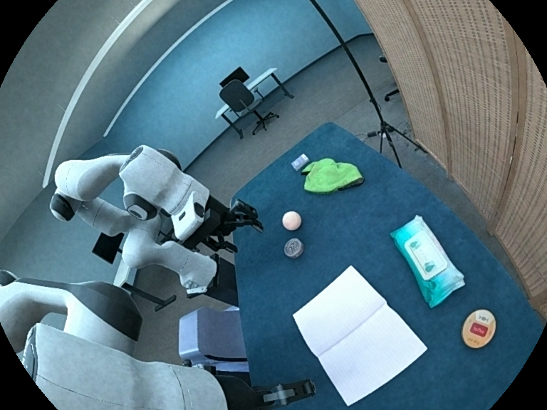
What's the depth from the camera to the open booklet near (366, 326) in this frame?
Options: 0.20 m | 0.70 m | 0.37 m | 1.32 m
0.37 m
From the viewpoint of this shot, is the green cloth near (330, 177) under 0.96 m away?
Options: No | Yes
Yes
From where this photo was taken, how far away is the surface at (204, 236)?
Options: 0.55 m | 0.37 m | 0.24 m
0.37 m
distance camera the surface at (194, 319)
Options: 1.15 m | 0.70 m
0.70 m
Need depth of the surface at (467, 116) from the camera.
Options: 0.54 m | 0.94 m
0.54 m
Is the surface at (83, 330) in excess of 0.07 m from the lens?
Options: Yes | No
Yes
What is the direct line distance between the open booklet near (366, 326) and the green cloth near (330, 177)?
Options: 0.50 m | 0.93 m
0.50 m
